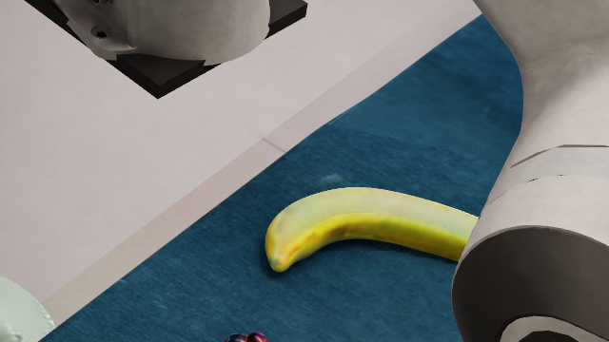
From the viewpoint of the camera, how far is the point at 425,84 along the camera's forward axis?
1231 mm

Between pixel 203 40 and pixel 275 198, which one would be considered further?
pixel 203 40

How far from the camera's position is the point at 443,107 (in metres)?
1.212

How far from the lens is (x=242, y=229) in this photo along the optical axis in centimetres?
108.1

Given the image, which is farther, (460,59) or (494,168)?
(460,59)

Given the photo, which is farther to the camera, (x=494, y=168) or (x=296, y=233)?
(x=494, y=168)

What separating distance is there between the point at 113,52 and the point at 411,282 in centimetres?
30.2

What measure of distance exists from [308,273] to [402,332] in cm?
7.9

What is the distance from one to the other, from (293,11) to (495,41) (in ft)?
0.567

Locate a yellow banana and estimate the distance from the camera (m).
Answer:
[437,223], 1.077 m

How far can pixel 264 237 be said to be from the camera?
1079mm

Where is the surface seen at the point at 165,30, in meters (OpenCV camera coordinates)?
(-0.107, -0.108, 1.177)

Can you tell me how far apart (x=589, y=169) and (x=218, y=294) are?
51.8 centimetres

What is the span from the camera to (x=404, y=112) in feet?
3.940

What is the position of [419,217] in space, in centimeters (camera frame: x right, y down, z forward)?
(8.1, 3.2, 107.7)

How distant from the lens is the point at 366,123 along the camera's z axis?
3.886 ft

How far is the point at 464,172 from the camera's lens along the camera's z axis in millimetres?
1159

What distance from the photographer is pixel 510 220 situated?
54.0cm
